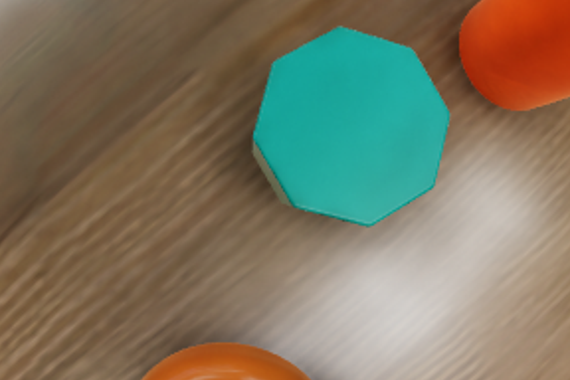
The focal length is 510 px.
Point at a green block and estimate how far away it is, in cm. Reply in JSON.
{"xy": [347, 123], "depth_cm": 9.6}
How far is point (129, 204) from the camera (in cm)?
13.7
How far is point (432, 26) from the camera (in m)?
0.136
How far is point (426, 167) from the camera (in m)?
0.097
